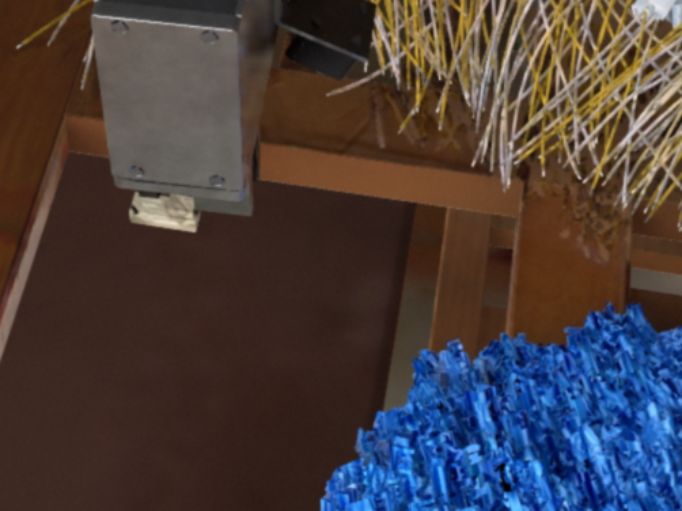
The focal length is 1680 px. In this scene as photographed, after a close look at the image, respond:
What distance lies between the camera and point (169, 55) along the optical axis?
1.637ft

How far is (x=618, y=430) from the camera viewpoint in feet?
2.091

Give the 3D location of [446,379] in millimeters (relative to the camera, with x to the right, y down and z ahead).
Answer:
(41, 49, 658)

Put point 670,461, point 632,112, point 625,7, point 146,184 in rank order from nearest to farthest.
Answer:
point 146,184 → point 670,461 → point 632,112 → point 625,7

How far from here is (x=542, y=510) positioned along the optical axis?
612 millimetres

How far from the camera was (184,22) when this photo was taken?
0.488 metres

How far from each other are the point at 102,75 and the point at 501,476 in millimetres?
218

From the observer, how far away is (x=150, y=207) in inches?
27.63

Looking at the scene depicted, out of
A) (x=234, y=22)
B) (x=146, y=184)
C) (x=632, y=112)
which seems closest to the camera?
(x=234, y=22)

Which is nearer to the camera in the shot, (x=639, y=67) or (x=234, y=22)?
(x=234, y=22)

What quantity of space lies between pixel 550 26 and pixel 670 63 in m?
0.057

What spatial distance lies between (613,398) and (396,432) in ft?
0.283

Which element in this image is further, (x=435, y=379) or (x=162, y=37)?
(x=435, y=379)

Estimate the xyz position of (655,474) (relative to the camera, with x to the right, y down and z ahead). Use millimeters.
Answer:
(117, 82, 629)

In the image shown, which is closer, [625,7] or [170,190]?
[170,190]

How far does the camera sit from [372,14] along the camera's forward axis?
60.4cm

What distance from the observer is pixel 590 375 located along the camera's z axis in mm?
651

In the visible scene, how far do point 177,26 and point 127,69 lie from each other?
0.089 feet

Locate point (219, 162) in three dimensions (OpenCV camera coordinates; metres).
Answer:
(-0.039, -0.030, 0.538)

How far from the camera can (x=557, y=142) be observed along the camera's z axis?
0.742 m

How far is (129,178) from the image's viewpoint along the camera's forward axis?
551 mm

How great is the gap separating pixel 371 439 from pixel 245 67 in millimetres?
184
